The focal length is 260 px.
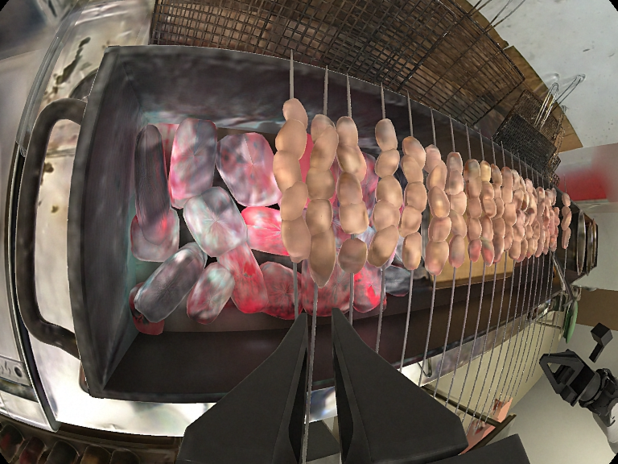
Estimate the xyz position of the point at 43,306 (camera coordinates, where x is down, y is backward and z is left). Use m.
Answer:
(0.114, -0.239, 0.407)

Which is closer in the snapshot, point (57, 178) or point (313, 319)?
point (313, 319)

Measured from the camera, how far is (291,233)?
11.8 centimetres

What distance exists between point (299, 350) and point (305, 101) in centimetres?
15.4

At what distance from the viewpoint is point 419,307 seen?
0.291 meters

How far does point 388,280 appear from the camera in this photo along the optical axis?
0.247 metres

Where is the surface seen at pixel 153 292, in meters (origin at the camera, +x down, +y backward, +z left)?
(0.038, -0.141, 0.098)

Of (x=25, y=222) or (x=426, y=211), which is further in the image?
(x=426, y=211)

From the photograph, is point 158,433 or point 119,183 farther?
point 158,433

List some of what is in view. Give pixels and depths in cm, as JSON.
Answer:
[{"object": "charcoal ember", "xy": [193, 159], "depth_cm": 16.2}, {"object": "meat skewer", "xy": [296, 248], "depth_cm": 11.8}, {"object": "wire grill basket", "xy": [518, 137], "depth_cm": 48.3}]

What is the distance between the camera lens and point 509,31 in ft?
1.068

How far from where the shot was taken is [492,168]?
0.195 meters

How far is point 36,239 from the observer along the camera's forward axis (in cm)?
23.8

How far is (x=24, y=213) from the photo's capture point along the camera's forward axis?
0.081 meters

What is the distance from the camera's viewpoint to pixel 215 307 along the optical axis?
171 millimetres

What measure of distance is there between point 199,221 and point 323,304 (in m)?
0.113

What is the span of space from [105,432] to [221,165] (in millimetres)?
1671

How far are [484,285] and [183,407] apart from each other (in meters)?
0.526
